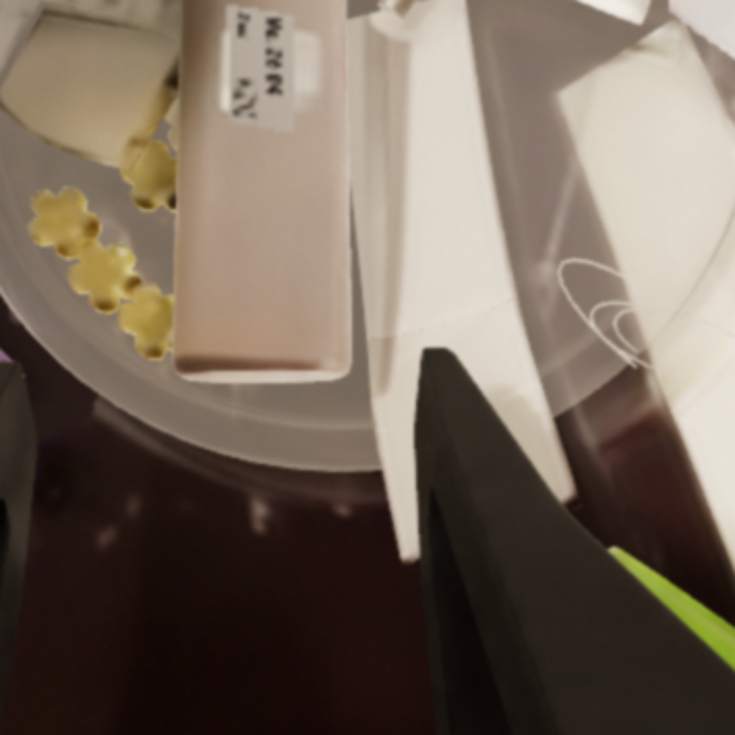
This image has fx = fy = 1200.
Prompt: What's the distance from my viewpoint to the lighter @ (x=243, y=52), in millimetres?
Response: Depth: 159 millimetres.

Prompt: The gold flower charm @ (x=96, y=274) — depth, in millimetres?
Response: About 165 millimetres.

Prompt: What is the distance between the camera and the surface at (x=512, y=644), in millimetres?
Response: 87 millimetres or so.

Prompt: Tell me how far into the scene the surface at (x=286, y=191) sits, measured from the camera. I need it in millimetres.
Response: Around 156 millimetres.

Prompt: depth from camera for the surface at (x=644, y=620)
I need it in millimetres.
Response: Depth: 86 millimetres.

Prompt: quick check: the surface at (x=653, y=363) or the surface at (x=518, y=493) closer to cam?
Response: I'd say the surface at (x=518, y=493).

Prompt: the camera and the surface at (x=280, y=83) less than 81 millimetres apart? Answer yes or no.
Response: no

